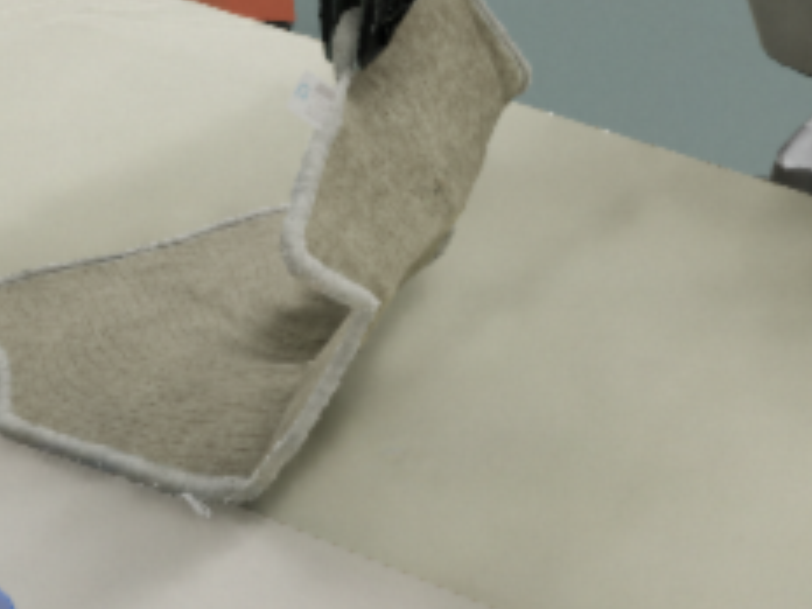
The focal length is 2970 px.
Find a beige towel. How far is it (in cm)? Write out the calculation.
Pixel: (152, 397)
Edges: (38, 451), (531, 82)
Size in the image = sqrt((531 - 38)^2 + (451 - 82)^2) = 616 px
Actual size: about 28.0 cm
Distance = focal length * actual size / size in the image = 2970 * 28.0 / 616 = 135.0 cm
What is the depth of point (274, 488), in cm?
130.3
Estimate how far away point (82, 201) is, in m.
1.518
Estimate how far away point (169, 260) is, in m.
1.457
